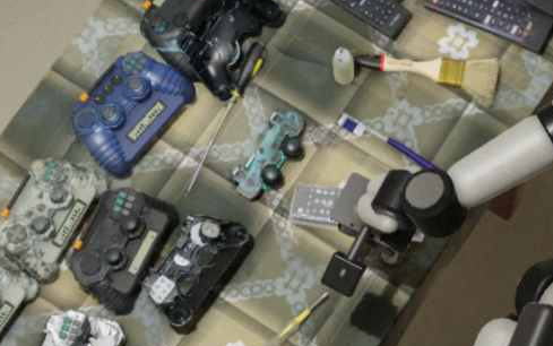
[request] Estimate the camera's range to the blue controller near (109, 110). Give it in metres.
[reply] 2.68 meters
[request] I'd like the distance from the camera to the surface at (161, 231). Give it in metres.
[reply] 2.65 meters
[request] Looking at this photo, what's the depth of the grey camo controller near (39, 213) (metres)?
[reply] 2.65 meters
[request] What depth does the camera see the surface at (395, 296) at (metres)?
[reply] 2.65 meters
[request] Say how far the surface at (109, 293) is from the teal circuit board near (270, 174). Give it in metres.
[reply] 0.26 meters
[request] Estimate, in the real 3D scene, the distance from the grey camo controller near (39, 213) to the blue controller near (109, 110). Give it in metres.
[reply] 0.16 meters
